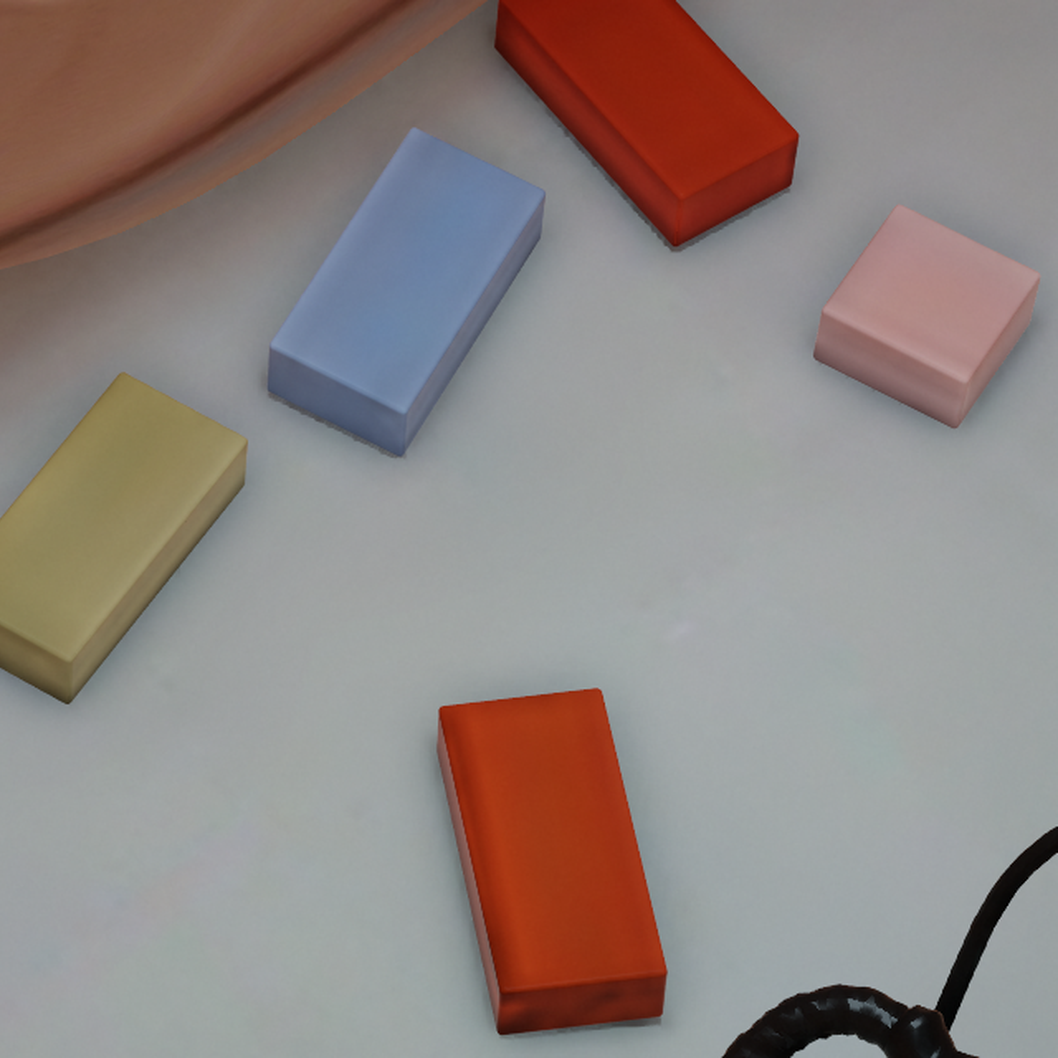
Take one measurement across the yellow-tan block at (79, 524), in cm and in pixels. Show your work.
Physical span ≈ 3.0 cm
Opposite edges: (28, 484), (160, 590)
Span in the image = √((160 − 28)² + (590 − 484)²) = 169 px
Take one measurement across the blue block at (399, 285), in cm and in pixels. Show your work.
Physical span ≈ 3.1 cm
Opposite edges: (334, 245), (479, 336)
Span in the image = √((479 − 334)² + (336 − 245)²) = 171 px
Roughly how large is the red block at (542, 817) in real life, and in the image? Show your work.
Physical span ≈ 6.0 cm
Opposite edges: (516, 697), (587, 1024)
Span in the image = √((587 − 516)² + (1024 − 697)²) = 335 px
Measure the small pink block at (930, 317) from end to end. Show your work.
Physical span ≈ 3.3 cm
Opposite edges: (846, 275), (1006, 355)
Span in the image = √((1006 − 846)² + (355 − 275)²) = 179 px
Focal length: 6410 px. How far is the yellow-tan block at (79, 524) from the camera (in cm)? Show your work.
Depth = focal length × physical span ÷ span in the image = 6410 × 3.0 ÷ 169 = 113.8 cm
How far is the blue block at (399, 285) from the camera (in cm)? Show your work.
Depth = focal length × physical span ÷ span in the image = 6410 × 3.1 ÷ 171 = 116.2 cm
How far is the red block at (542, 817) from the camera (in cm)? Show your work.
Depth = focal length × physical span ÷ span in the image = 6410 × 6.0 ÷ 335 = 114.8 cm
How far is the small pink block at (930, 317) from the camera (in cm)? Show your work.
Depth = focal length × physical span ÷ span in the image = 6410 × 3.3 ÷ 179 = 118.2 cm
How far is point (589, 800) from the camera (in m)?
1.092
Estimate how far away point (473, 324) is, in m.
1.157
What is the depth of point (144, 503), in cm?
112.4
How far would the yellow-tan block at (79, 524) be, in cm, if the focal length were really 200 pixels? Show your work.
Depth = focal length × physical span ÷ span in the image = 200 × 3.0 ÷ 169 = 3.6 cm
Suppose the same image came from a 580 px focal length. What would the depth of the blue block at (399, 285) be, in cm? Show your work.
Depth = focal length × physical span ÷ span in the image = 580 × 3.1 ÷ 171 = 10.5 cm
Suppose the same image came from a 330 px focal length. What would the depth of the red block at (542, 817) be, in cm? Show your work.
Depth = focal length × physical span ÷ span in the image = 330 × 6.0 ÷ 335 = 5.9 cm
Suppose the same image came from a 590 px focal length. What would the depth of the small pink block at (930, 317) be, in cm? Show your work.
Depth = focal length × physical span ÷ span in the image = 590 × 3.3 ÷ 179 = 10.9 cm
